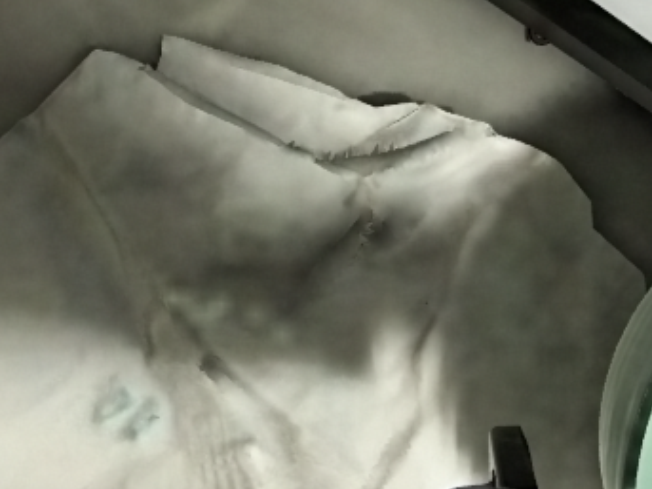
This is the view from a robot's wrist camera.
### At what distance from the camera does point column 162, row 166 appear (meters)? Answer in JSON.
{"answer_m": 0.200}

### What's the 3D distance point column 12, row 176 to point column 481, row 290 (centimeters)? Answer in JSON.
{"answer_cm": 13.3}

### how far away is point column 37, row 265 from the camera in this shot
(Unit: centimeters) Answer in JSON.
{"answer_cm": 21.6}

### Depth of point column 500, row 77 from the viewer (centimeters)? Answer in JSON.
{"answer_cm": 20.9}

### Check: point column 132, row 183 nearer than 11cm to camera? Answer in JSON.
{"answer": false}

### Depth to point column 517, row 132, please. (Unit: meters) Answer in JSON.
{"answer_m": 0.211}

